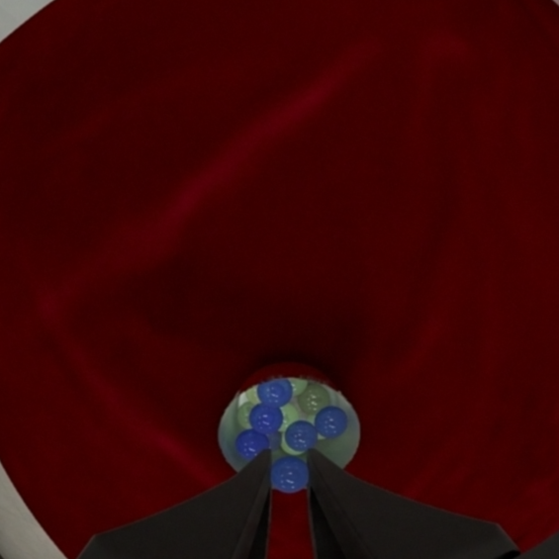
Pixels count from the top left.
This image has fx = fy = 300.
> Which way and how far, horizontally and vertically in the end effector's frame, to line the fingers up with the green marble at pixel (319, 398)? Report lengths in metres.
right 0.013; up 0.015
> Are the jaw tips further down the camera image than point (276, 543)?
no
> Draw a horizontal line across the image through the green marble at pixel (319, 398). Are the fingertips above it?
no
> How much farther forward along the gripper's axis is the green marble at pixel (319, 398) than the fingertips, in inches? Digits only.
0.9
